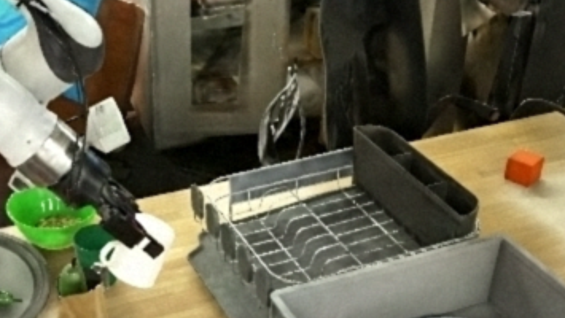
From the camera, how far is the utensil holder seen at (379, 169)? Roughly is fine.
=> Approx. 1.5 metres.
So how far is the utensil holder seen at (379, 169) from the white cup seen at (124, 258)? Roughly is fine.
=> Approx. 0.5 metres.
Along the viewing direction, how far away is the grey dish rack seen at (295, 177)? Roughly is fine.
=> Approx. 1.6 metres.
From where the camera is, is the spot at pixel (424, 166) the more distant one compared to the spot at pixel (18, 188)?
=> Yes.
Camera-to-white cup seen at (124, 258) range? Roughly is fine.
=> Approx. 1.2 metres.
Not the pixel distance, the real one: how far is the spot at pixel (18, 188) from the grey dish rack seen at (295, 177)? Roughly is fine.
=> Approx. 0.5 metres.
